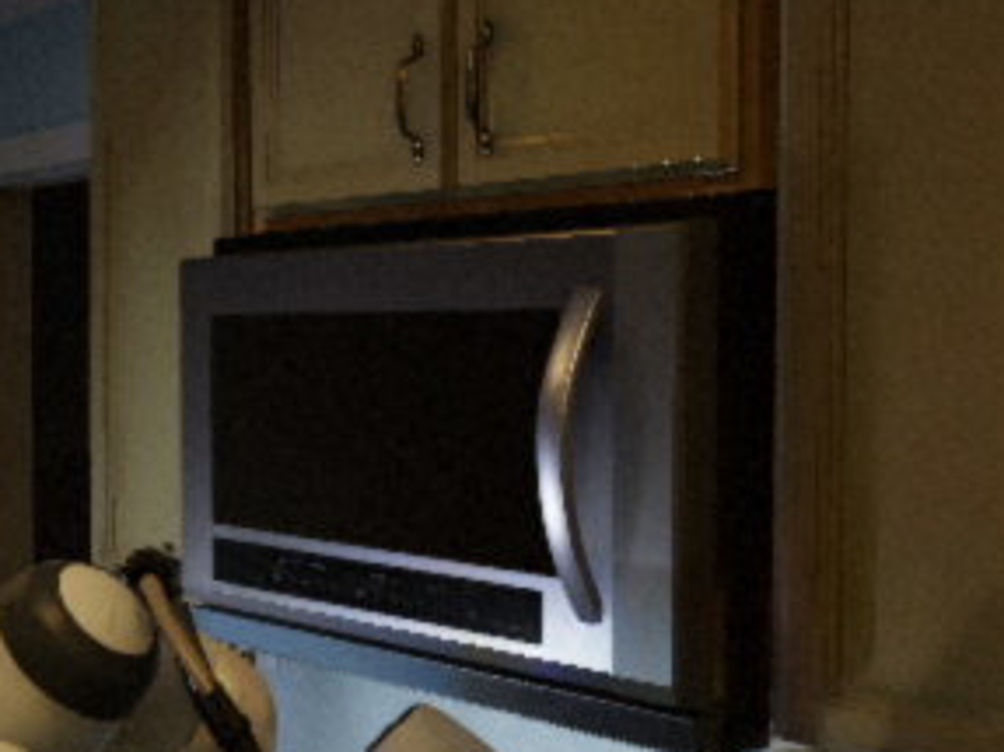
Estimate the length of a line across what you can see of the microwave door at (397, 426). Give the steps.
Real size ≈ 37.5 cm
Opposite edges: (397, 242), (397, 642)
Apparent size = 642 - 242 = 400 px
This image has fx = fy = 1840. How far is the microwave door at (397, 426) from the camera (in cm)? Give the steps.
Distance from the camera = focal length * real size / apparent size = 1840 * 37.5 / 400 = 172.5 cm
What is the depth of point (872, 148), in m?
1.385
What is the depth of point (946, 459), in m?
1.336
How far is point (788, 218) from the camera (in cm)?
144.2
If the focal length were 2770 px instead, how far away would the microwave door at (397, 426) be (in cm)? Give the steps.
Distance from the camera = focal length * real size / apparent size = 2770 * 37.5 / 400 = 259.7 cm
